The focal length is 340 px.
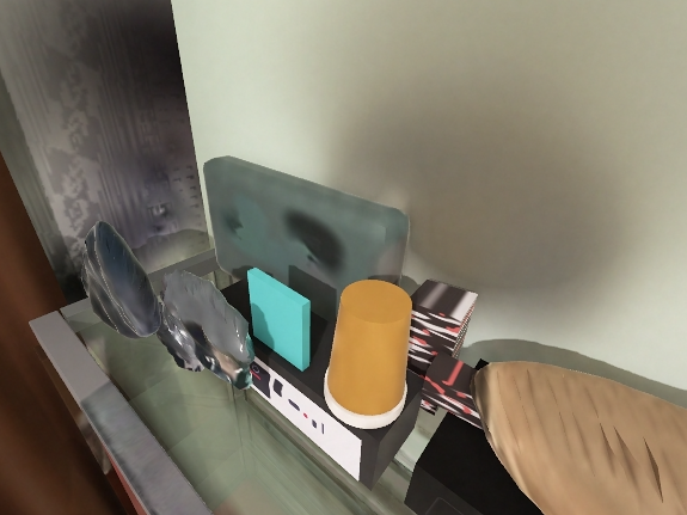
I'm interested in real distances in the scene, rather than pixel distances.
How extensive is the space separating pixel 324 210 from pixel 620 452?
0.414 meters

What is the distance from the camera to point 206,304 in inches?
15.99

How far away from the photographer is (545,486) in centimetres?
29.9

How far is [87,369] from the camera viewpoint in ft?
1.789

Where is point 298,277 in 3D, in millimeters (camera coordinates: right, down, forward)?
(-84, 37, 614)

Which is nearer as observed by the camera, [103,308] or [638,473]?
[638,473]

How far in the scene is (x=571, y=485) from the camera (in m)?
0.288

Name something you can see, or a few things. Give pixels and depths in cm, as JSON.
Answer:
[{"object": "orange cup", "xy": [365, 325], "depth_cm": 32.4}, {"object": "teal box", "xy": [277, 304], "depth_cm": 42.1}]

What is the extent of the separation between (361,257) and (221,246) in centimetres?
39.2

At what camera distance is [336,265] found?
0.538 meters

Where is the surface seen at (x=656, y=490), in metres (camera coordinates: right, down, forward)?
(0.233, 0.174, 0.259)

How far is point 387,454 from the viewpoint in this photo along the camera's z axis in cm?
41.9

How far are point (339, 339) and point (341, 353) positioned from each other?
0.015 meters

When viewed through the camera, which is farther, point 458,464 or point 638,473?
point 458,464

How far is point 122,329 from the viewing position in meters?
0.548

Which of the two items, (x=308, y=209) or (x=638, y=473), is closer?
(x=638, y=473)

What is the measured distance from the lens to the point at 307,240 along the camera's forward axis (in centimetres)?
56.0

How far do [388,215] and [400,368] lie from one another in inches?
8.39
